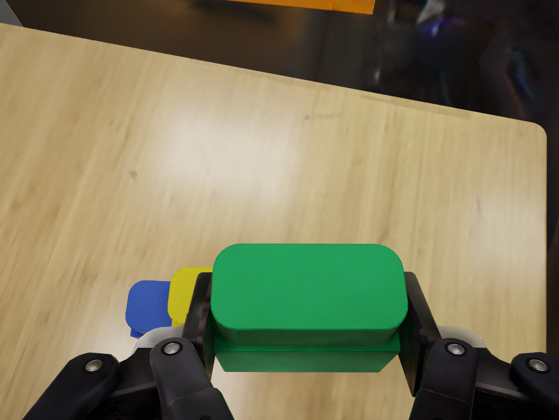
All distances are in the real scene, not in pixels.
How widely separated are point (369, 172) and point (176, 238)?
0.562 feet

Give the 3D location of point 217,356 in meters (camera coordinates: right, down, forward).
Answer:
(-0.021, 0.050, 0.161)

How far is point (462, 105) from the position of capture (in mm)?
1349

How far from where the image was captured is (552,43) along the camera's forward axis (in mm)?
1436

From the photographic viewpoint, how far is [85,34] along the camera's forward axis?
1.41 meters

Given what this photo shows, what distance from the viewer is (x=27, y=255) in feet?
1.21

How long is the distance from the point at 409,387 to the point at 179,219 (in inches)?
10.70

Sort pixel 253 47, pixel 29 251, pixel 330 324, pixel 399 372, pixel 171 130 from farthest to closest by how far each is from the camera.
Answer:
pixel 253 47
pixel 171 130
pixel 29 251
pixel 399 372
pixel 330 324

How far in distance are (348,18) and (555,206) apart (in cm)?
81.0

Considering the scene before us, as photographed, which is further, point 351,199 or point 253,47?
point 253,47

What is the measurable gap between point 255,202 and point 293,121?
0.08 meters

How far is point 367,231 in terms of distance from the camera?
1.254ft

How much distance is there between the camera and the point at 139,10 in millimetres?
1443

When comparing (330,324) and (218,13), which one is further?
(218,13)

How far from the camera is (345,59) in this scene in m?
1.40

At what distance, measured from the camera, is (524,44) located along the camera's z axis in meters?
1.43

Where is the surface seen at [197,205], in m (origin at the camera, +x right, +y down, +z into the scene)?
(-0.068, -0.004, 0.387)

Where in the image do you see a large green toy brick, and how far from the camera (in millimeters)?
(358, 301), 141 millimeters
